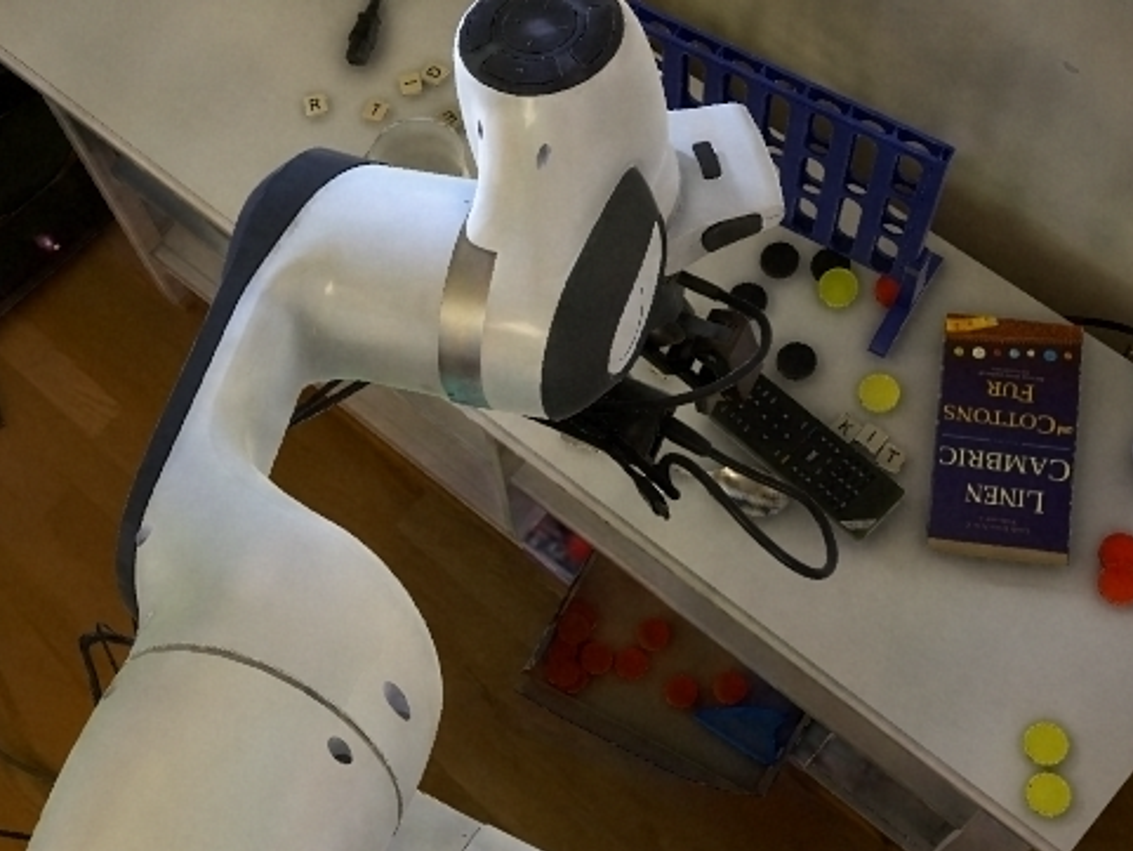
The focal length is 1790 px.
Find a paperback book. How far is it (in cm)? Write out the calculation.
Location: (983, 446)
Endpoints: (996, 558), (1017, 321)
Size in the image = √((1017 - 996)² + (558 - 321)²) = 238 px
Physical size ≈ 19.5 cm
Distance from the camera = focal length × physical size / size in the image = 1790 × 19.5 / 238 = 146.7 cm
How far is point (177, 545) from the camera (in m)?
0.637
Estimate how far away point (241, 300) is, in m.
0.749
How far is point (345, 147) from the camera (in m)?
1.598
